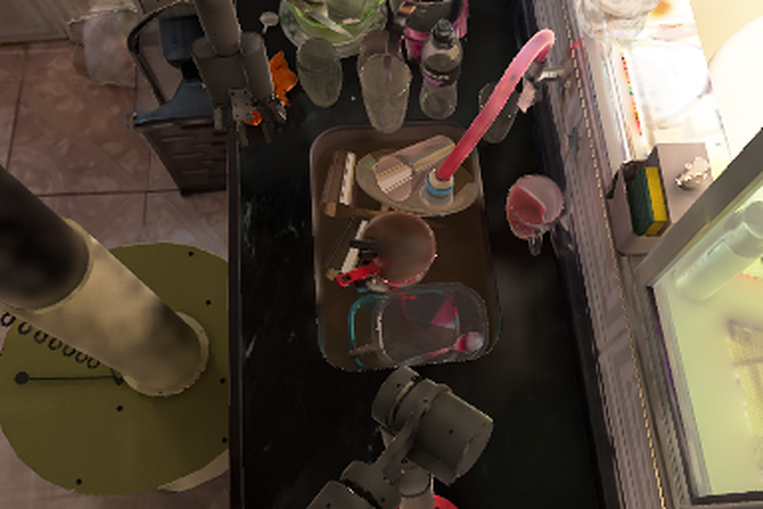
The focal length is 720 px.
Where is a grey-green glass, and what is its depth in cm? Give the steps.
Location: (316, 84)
Edge pixels: (318, 37), (318, 104)
Size in the image = 104 − 37 = 67 px
True size ≈ 11.5 cm
Depth = focal length × true size / size in the image = 720 × 11.5 / 67 = 123.6 cm
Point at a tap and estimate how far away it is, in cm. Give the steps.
Location: (434, 193)
Edge pixels: (427, 208), (542, 30)
Size in the image = √((542 − 427)² + (208 − 30)²) = 212 px
True size ≈ 29.2 cm
Depth = focal length × true size / size in the image = 720 × 29.2 / 212 = 99.2 cm
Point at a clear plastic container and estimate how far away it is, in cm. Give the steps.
Location: (412, 335)
Edge pixels: (371, 329), (486, 318)
Size in the image = √((486 − 371)² + (329 − 318)²) = 116 px
True size ≈ 19.6 cm
Depth = focal length × true size / size in the image = 720 × 19.6 / 116 = 121.7 cm
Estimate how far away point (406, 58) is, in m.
1.360
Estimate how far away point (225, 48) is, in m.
0.989
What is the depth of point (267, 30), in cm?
135.0
